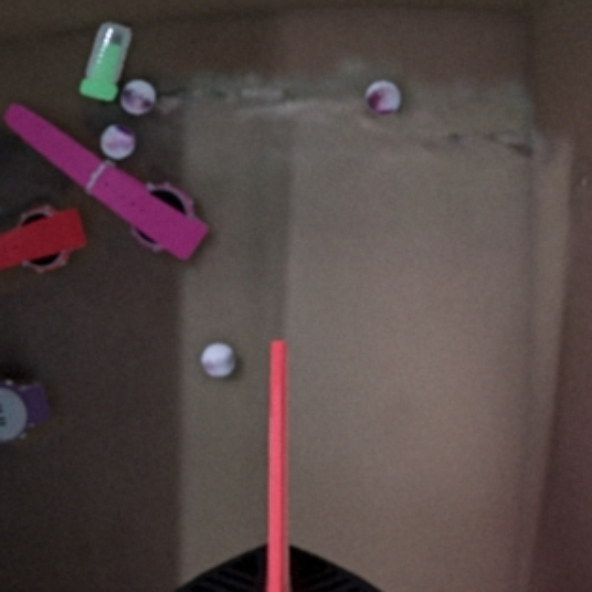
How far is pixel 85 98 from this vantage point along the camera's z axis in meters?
0.404

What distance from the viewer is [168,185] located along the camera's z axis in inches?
15.97

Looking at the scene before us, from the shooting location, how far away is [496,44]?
0.399 m

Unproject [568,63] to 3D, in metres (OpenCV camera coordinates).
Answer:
(0.133, -0.120, 0.338)

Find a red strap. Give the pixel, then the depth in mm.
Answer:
[32, 242], 384 mm

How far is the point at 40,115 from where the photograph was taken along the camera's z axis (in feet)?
1.329

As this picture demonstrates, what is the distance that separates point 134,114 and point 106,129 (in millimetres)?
18

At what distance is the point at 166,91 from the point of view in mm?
404

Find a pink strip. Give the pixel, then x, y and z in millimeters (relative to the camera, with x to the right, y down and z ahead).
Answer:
(144, 206), at (-80, -49, 384)

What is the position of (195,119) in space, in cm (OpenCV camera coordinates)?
(-5.6, -10.1, 40.6)

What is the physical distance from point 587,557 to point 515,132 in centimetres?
23.7

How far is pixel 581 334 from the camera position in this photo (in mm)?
348

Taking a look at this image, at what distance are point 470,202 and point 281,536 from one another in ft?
1.130

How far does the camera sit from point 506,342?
42.3 cm

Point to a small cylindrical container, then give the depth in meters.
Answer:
[114,36], 0.383 meters

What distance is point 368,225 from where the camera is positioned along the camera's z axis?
41.4 centimetres
